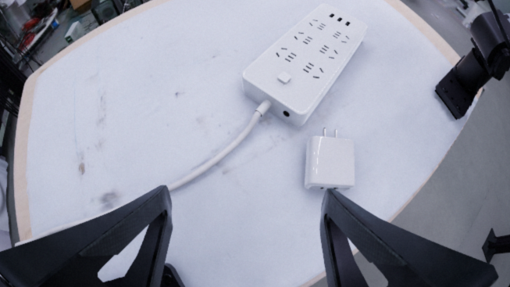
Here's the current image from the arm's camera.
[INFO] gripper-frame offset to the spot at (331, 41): Right by 11.0 centimetres, up by 6.5 centimetres, forward by 21.0 centimetres
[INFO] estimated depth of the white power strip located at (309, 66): 24.0 centimetres
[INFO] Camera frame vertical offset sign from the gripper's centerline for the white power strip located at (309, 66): Up
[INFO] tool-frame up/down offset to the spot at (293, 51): Up by 5.0 centimetres
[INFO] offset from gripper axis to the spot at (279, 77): Right by 3.3 centimetres, up by 2.4 centimetres
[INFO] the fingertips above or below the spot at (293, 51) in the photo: Below
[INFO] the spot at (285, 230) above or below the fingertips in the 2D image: Below
